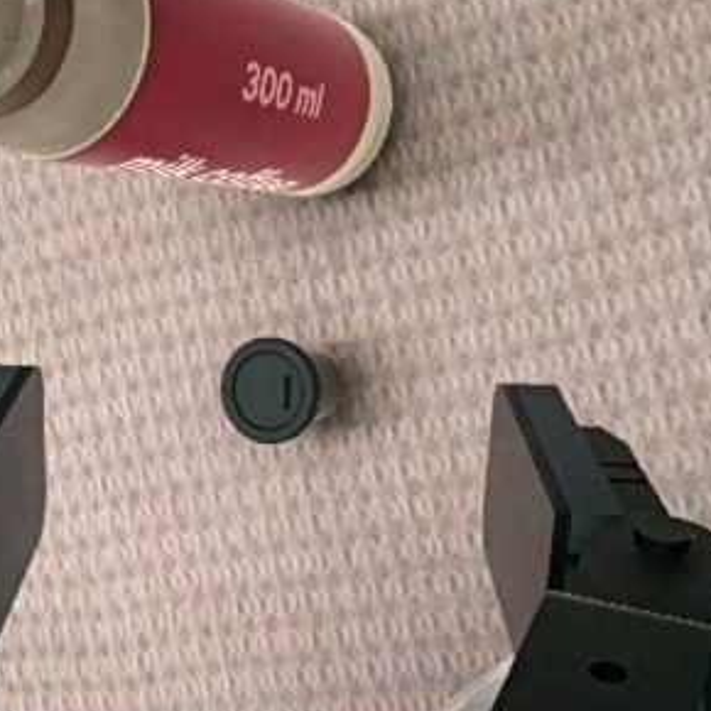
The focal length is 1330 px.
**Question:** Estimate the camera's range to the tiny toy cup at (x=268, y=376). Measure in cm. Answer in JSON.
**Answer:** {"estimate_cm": 37.4}

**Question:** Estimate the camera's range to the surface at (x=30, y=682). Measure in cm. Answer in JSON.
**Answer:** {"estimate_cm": 45.0}

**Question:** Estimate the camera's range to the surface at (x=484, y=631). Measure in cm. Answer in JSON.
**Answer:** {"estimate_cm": 38.5}

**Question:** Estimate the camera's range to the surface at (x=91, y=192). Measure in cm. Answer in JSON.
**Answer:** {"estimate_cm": 43.3}

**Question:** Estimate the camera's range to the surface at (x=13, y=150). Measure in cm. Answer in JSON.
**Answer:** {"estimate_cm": 27.6}

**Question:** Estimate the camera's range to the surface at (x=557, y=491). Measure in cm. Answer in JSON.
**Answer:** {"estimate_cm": 12.6}

